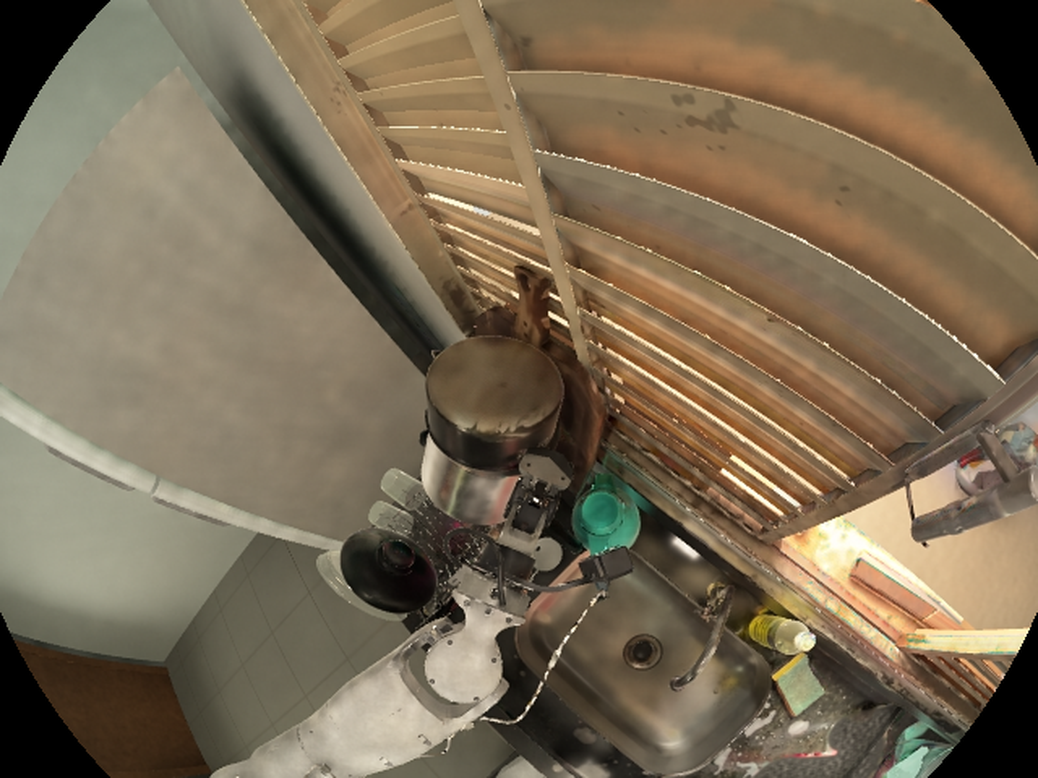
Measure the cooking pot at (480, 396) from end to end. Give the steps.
Physical size ≈ 17.5 cm
Edge pixels: (494, 335), (494, 471)
Size in pixels = 471 - 335 = 136 px
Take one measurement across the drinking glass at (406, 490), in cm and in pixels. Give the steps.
Physical size ≈ 9.7 cm
Edge pixels: (384, 473), (422, 502)
Size in pixels = √((422 - 384)² + (502 - 473)²) = 48 px
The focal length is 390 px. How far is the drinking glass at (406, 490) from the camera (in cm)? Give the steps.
Depth = focal length · physical size / size in pixels = 390 · 9.7 / 48 = 78.8 cm
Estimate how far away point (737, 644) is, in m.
0.605
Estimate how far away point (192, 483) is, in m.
0.646
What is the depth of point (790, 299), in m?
0.185
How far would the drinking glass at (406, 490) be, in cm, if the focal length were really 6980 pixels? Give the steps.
Depth = focal length · physical size / size in pixels = 6980 · 9.7 / 48 = 1410.5 cm
